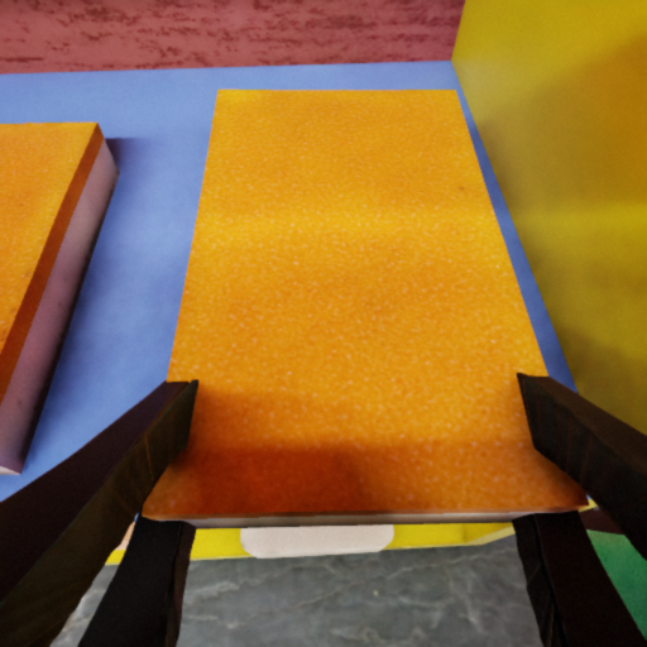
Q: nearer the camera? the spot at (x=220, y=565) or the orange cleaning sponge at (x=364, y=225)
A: orange cleaning sponge at (x=364, y=225)
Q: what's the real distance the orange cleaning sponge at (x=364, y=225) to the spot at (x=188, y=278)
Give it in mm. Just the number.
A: 40
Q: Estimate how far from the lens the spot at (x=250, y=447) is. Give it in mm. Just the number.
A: 73
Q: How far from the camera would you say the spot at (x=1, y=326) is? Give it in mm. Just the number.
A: 107
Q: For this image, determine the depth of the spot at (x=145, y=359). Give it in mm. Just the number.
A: 127
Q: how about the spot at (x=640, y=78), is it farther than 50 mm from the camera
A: Yes
